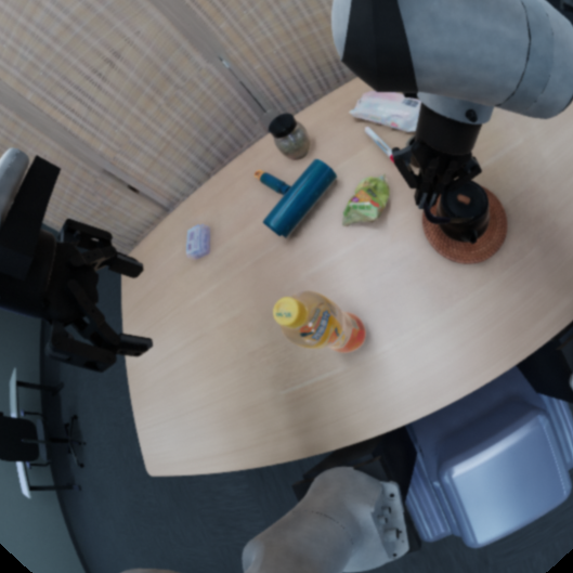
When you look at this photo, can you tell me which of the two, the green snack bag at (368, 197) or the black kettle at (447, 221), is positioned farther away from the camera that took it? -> The green snack bag is further.
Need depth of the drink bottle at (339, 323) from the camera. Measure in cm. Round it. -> 32 cm or so.
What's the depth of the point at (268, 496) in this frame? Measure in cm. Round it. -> 113 cm, roughly.
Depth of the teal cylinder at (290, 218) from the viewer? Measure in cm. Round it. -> Approximately 54 cm.
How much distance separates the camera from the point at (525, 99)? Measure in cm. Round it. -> Looks like 9 cm.
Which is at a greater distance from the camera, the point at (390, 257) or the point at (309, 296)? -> The point at (390, 257), I'd say.
